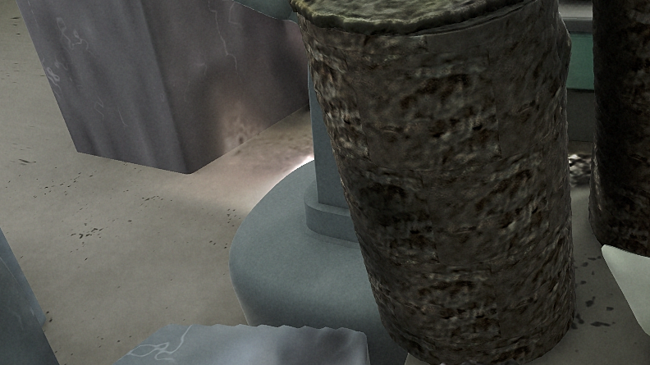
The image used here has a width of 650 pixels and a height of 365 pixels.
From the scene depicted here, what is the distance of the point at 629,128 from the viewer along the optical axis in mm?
694

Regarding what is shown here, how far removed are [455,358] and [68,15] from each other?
184.8 cm

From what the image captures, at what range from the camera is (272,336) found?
1.30 m

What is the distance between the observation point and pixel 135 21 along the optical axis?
203.0cm

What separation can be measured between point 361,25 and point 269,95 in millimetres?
1991

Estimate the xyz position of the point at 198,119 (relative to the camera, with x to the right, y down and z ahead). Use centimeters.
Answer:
(-39.1, -19.6, 228.1)

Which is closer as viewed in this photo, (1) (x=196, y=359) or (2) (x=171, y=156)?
(1) (x=196, y=359)

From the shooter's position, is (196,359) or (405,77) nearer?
(405,77)

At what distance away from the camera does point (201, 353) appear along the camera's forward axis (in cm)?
132.7

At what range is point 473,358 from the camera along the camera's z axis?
2.294 ft

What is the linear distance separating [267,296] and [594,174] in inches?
32.28

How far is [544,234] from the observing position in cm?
63.4

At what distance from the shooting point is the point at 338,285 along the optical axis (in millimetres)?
1403

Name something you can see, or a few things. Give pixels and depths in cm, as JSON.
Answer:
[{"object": "tall dark rough cylinder", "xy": [517, 214], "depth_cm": 60.4}]

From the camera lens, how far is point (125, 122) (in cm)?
235.6

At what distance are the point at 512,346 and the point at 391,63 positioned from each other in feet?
1.07

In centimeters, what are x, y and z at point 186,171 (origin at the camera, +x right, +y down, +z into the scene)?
(-43.9, -3.4, 235.0)

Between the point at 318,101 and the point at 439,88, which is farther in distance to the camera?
the point at 318,101
